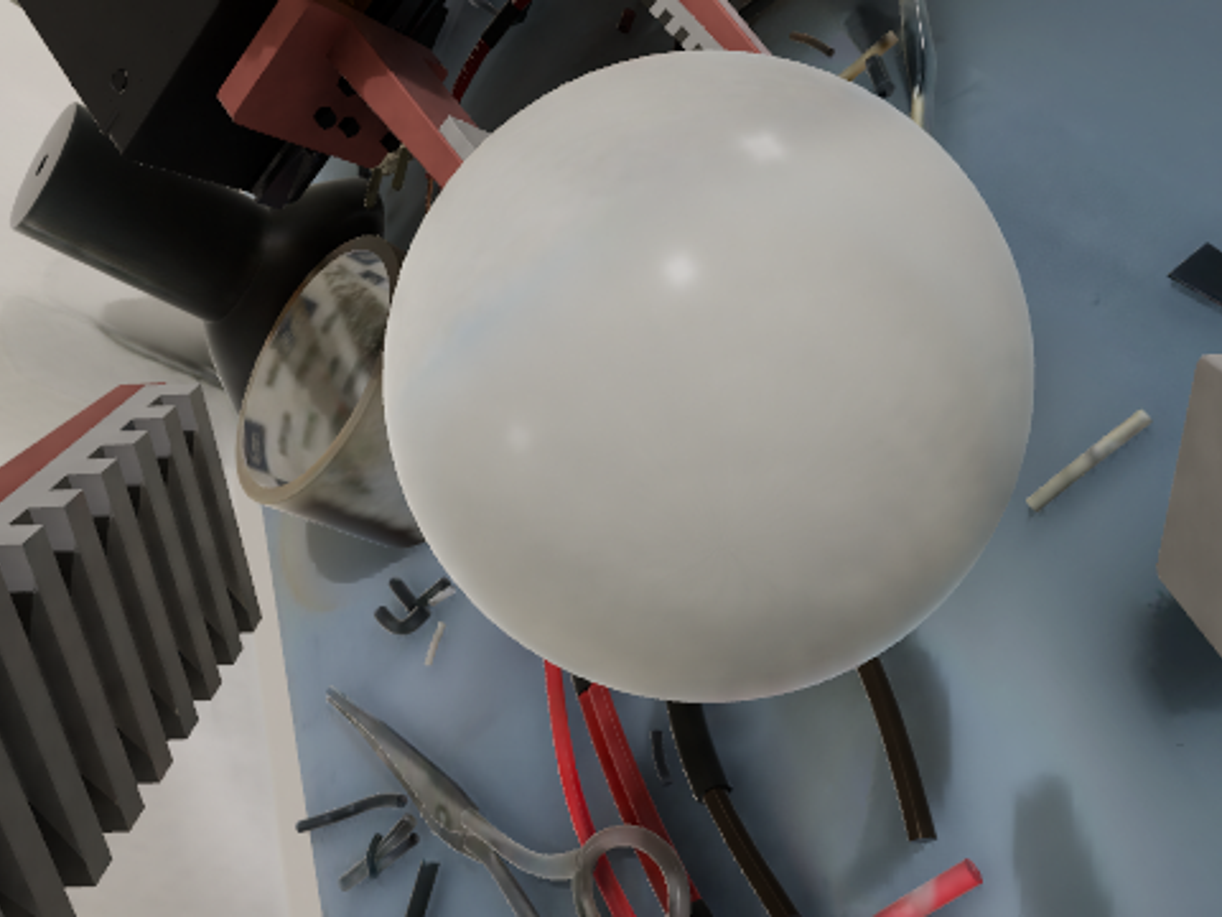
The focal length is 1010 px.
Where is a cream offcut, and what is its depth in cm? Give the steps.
Pixel: (1057, 487)
Edge pixels: (1029, 506), (1146, 415)
Span in pixels = sqrt((1146 - 1029)^2 + (506 - 415)^2) = 148 px
Real span ≈ 2.4 cm
Distance from the camera = focal length * real span / span in pixels = 1010 * 2.4 / 148 = 16.4 cm
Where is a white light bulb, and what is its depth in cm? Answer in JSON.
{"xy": [729, 309], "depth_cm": 6.7}
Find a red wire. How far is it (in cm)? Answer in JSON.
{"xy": [561, 734], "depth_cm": 23.4}
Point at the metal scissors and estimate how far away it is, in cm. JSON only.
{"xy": [454, 811], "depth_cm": 24.8}
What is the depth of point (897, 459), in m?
0.070
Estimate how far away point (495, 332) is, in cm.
7.2
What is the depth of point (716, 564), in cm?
7.1
